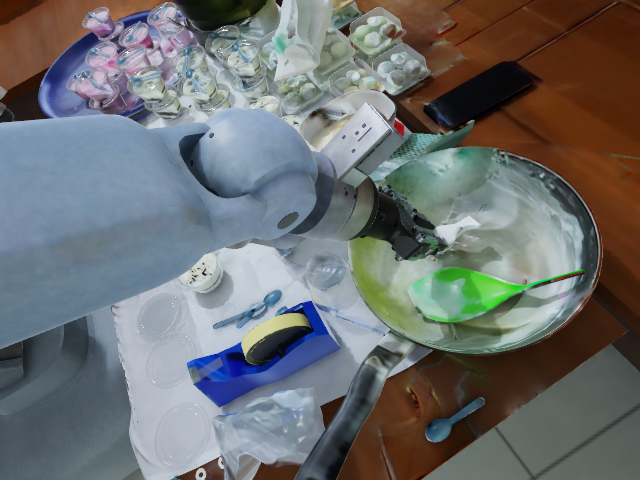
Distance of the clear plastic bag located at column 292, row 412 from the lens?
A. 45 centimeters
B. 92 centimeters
A
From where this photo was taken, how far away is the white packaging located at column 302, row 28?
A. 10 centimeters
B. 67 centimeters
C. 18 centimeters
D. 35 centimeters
B
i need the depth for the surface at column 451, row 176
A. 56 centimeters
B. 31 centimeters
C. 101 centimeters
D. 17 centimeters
A
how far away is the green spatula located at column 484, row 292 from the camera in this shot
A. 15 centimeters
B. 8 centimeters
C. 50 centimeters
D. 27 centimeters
C
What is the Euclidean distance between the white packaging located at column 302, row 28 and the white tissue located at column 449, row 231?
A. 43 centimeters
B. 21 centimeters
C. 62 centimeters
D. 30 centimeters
A
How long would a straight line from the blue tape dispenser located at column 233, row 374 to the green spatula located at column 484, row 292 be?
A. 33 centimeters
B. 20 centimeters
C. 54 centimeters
A
